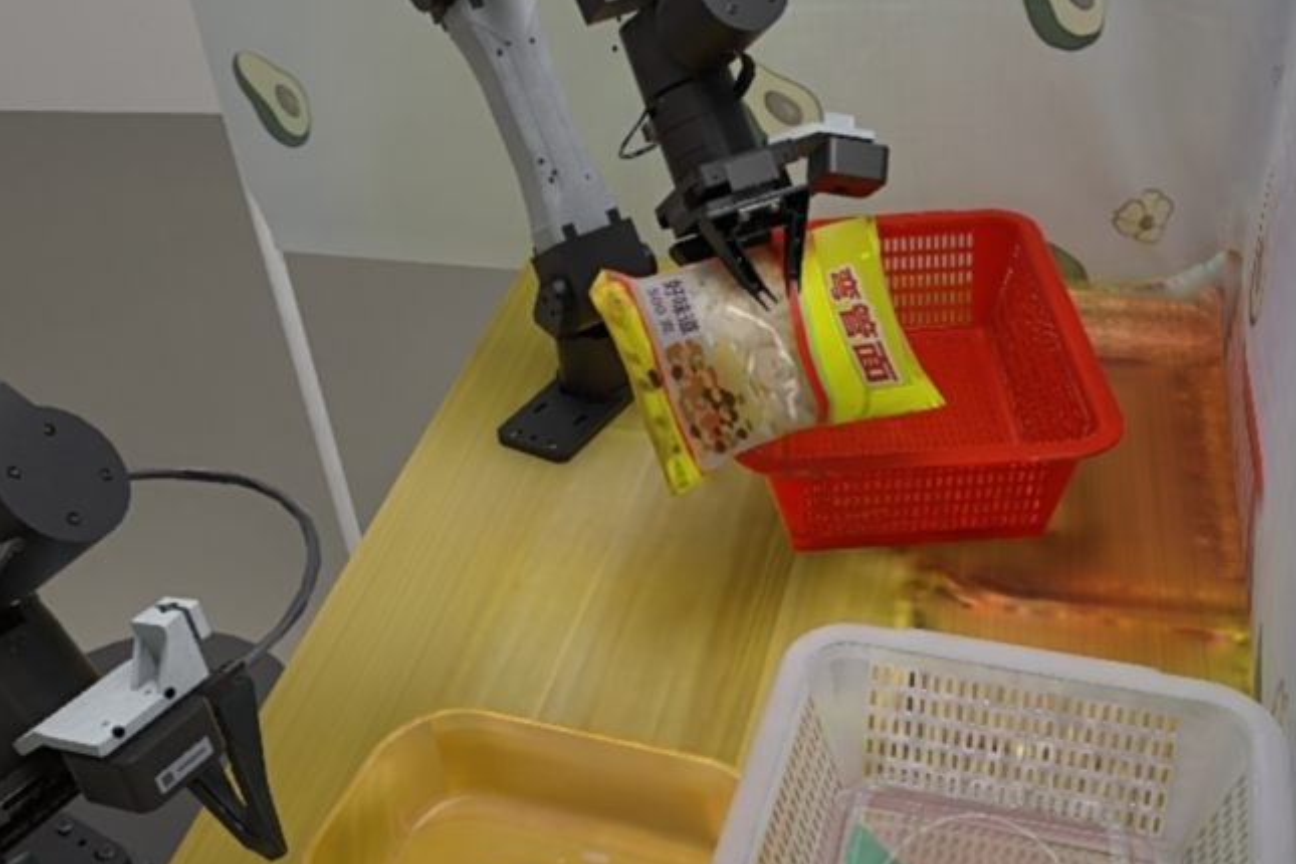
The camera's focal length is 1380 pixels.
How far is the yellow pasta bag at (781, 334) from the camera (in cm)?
85.7
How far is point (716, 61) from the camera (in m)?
0.790
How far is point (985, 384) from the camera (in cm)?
110.2
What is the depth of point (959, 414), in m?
1.073
